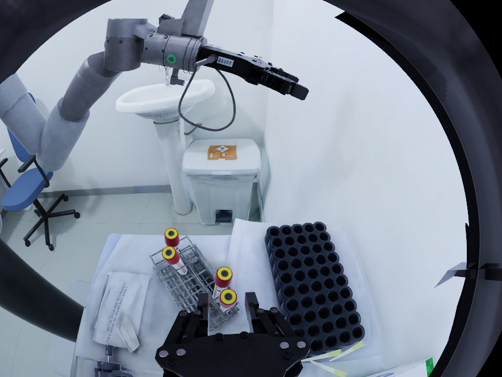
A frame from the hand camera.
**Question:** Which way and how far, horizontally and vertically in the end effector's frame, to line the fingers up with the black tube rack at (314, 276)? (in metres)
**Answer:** right by 0.119m, down by 0.028m

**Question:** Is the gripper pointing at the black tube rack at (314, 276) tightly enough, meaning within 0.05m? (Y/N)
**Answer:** N

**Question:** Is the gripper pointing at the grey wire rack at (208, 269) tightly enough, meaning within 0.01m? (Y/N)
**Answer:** N

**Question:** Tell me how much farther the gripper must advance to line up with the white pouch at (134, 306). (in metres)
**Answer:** 0.055m

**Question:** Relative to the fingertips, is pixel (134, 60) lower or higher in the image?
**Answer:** higher

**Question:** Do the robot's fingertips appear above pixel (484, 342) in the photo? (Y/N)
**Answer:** Y

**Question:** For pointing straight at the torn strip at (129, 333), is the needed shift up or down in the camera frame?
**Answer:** down

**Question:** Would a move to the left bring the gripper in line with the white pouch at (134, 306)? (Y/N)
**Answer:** Y

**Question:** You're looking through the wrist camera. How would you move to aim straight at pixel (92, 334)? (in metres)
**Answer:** left by 0.174m, down by 0.092m

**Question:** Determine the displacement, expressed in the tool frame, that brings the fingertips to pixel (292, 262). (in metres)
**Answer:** right by 0.093m, down by 0.016m, forward by 0.088m

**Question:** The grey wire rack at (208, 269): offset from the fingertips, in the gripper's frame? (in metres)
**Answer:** left by 0.018m, down by 0.021m, forward by 0.089m

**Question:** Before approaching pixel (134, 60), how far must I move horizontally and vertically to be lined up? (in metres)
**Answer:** left by 0.127m, up by 0.270m

